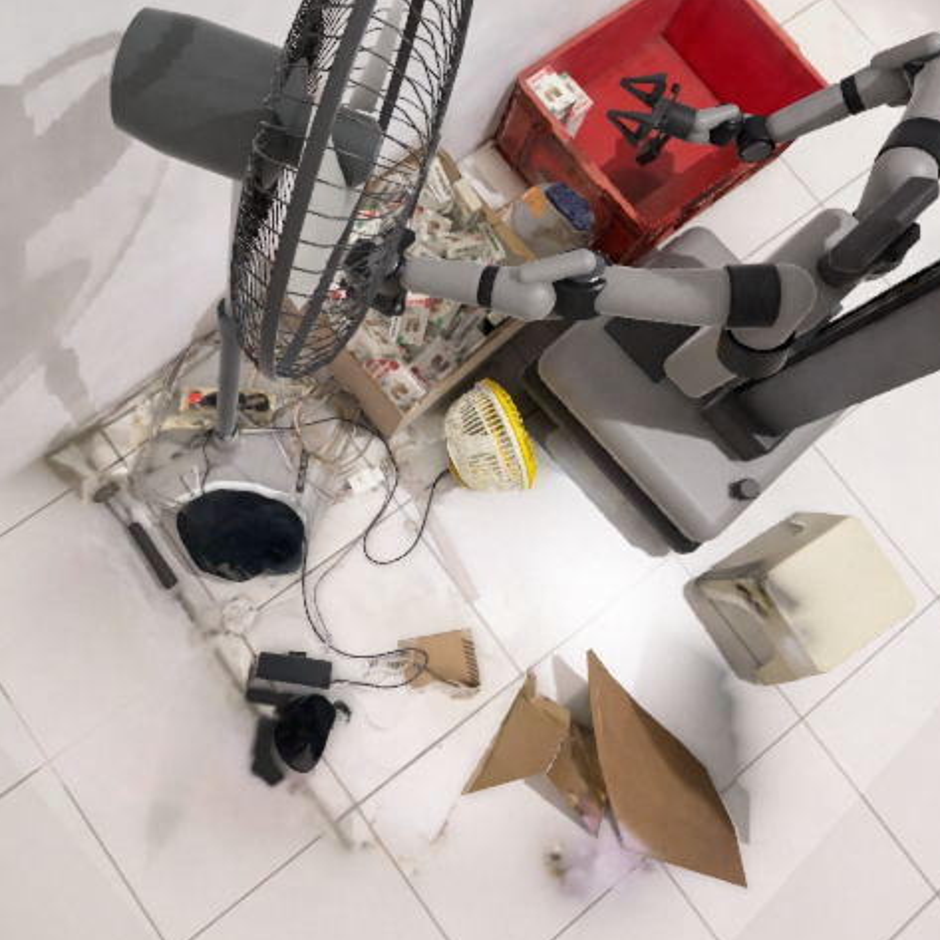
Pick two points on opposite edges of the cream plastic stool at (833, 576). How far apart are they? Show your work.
Physical size ~ 26.2 cm
Endpoints: (761, 625), (878, 546)
Size in pixels = sqrt((878 - 761)**2 + (625 - 546)**2) = 141 px
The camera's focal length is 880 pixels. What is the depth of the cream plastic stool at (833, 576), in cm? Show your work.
Depth = focal length * physical size / size in pixels = 880 * 26.2 / 141 = 163.5 cm
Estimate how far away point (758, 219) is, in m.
1.982
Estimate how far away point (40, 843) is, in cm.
156.6
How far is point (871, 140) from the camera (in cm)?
205.7
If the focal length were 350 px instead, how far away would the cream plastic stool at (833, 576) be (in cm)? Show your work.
Depth = focal length * physical size / size in pixels = 350 * 26.2 / 141 = 65.0 cm
